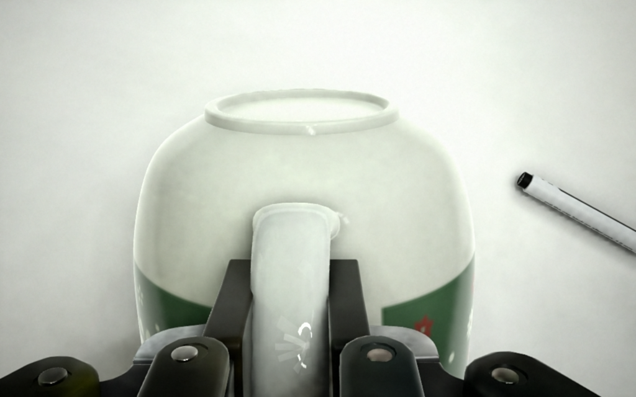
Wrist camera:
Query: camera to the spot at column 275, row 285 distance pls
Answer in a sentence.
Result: The spot at column 275, row 285 sits 11.3 cm from the camera.
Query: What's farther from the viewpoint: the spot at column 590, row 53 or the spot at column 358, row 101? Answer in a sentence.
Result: Between the spot at column 358, row 101 and the spot at column 590, row 53, the one that lies farther from the camera is the spot at column 590, row 53.
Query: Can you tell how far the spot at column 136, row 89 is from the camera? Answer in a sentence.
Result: The depth of the spot at column 136, row 89 is 29.4 cm.
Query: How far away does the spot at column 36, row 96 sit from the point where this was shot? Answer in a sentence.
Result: The spot at column 36, row 96 lies at roughly 29.1 cm from the camera.
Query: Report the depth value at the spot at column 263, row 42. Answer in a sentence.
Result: From the lens, the spot at column 263, row 42 is about 29.9 cm away.
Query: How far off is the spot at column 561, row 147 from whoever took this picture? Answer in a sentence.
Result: The z-distance from the camera to the spot at column 561, row 147 is 29.7 cm.
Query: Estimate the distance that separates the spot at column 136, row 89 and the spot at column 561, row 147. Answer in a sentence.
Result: In the real scene, the spot at column 136, row 89 and the spot at column 561, row 147 are separated by 22.6 cm, point to point.
